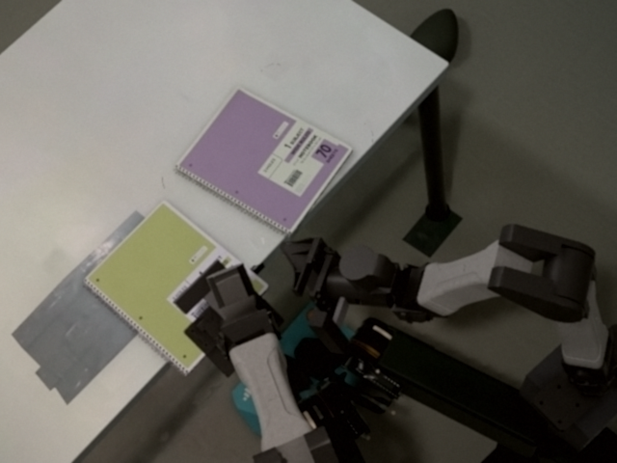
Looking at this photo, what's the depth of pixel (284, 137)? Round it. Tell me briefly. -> From the lens, pixel (284, 137) is about 5 feet away.
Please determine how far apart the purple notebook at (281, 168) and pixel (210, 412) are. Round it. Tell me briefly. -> The purple notebook at (281, 168) and pixel (210, 412) are 3 feet apart.
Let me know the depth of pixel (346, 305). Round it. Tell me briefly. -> Looking through the camera, pixel (346, 305) is about 5 feet away.
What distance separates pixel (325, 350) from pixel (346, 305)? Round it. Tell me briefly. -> The distance from pixel (325, 350) to pixel (346, 305) is 3 feet.
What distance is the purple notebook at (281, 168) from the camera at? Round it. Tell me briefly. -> The distance from the camera to the purple notebook at (281, 168) is 5 feet.
